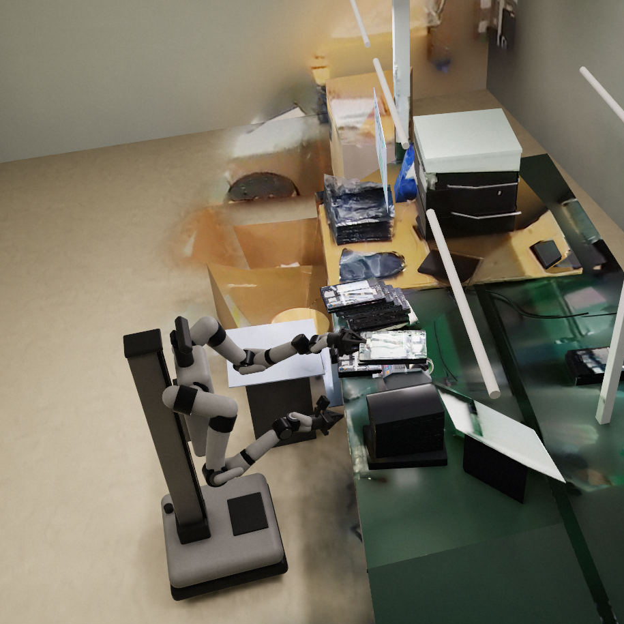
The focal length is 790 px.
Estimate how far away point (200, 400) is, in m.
2.693
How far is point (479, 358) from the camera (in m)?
1.876
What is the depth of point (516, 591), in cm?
245.1
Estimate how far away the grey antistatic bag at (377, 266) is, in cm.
379.4
